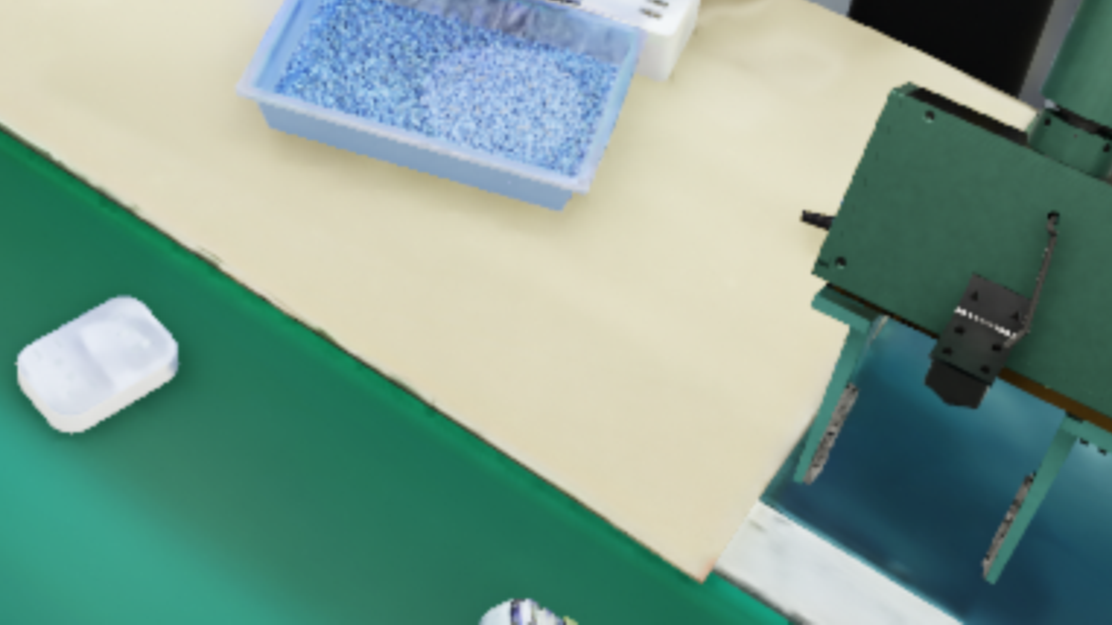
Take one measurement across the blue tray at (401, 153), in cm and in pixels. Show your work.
True size ≈ 22.4 cm
Edge pixels: (271, 25), (615, 124)
Size in the image = √((615 - 271)² + (124 - 25)²) = 358 px
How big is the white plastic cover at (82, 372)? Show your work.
True size ≈ 8.5 cm
Edge pixels: (32, 402), (163, 324)
Size in the image = √((163 - 32)² + (402 - 324)²) = 152 px
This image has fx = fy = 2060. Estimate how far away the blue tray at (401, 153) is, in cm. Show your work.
Distance = focal length × true size / size in the image = 2060 × 22.4 / 358 = 128.9 cm
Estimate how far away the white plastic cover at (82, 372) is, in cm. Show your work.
Distance = focal length × true size / size in the image = 2060 × 8.5 / 152 = 115.2 cm
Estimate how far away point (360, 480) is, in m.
1.12
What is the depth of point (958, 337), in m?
0.84
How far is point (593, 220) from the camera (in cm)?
125.0
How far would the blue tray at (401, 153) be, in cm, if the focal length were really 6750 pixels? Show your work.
Distance = focal length × true size / size in the image = 6750 × 22.4 / 358 = 422.3 cm
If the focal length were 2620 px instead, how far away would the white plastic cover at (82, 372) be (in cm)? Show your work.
Distance = focal length × true size / size in the image = 2620 × 8.5 / 152 = 146.5 cm
